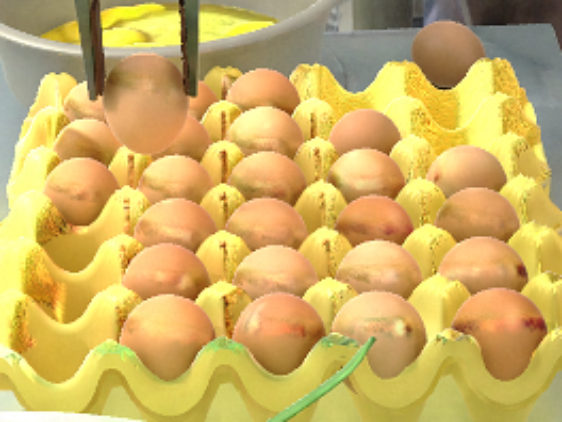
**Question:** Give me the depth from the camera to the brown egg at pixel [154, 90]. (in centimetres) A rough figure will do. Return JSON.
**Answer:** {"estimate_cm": 92}

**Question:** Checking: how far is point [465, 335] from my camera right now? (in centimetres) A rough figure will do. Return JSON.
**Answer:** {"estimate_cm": 85}

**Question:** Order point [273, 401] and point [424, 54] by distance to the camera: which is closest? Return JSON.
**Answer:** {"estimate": "point [273, 401]"}

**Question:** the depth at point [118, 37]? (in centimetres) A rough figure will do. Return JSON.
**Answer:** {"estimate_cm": 125}

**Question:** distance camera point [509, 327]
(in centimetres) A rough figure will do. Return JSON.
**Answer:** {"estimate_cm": 85}

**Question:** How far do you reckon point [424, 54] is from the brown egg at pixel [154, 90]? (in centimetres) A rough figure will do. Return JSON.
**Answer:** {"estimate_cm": 32}

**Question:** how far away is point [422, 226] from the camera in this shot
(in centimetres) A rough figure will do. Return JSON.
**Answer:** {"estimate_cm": 93}

